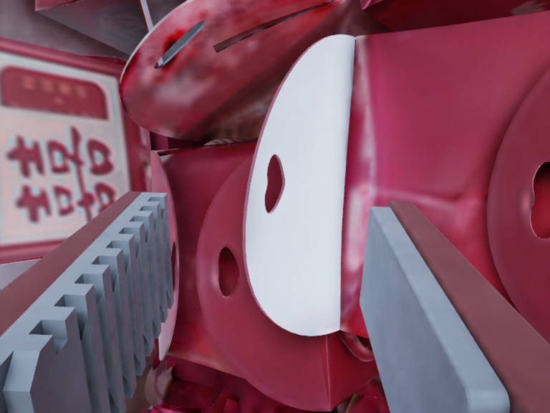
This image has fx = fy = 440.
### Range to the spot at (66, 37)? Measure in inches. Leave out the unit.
12

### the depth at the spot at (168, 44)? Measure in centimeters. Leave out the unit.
13

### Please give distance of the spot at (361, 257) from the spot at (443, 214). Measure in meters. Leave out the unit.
0.03

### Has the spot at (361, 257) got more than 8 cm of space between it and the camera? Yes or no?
yes

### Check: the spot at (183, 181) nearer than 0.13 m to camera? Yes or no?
no

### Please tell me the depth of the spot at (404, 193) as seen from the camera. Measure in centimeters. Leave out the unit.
12

